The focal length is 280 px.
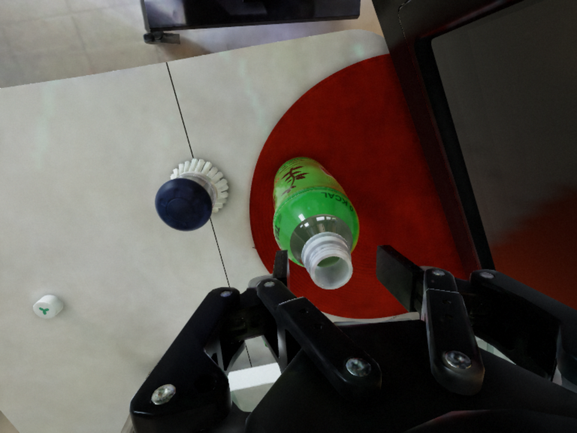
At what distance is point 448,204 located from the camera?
13.02 inches

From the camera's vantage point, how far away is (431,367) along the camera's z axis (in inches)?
2.85

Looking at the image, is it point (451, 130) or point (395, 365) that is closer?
point (395, 365)

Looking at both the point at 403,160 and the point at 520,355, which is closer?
the point at 520,355

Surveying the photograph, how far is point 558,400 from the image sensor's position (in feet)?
0.215

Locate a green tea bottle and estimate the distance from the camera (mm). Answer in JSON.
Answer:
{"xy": [306, 233], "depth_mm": 185}

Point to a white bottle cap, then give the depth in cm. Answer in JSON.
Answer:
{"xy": [48, 303], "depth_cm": 38.9}

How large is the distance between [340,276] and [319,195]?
5.9 centimetres

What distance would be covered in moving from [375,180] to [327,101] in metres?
0.116

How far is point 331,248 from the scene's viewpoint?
0.531ft

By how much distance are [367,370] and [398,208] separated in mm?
336

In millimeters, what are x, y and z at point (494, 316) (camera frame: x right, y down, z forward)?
(87, 42, 116)

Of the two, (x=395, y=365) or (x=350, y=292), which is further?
(x=350, y=292)

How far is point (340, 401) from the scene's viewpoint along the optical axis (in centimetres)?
6.7

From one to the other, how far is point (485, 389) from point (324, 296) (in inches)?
14.27

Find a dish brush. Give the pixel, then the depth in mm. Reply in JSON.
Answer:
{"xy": [200, 198], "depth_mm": 280}

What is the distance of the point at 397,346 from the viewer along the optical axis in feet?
0.276

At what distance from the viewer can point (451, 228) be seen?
1.179 feet

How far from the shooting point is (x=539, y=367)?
0.312 feet

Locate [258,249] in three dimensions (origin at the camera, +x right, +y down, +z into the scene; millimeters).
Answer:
(-42, 46, 386)
